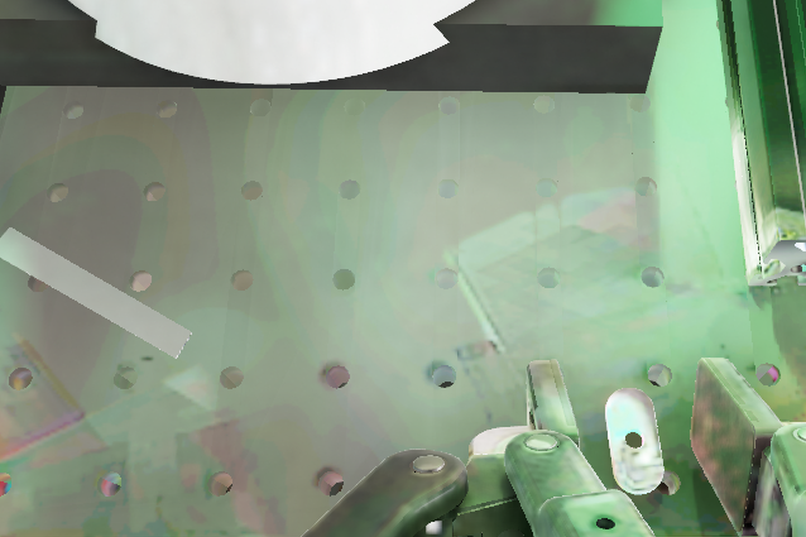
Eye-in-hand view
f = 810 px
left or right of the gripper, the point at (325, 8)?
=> Left
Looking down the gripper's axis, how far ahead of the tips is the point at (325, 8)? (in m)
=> 0.017 meters
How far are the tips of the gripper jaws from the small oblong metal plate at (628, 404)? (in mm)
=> 8 millimeters
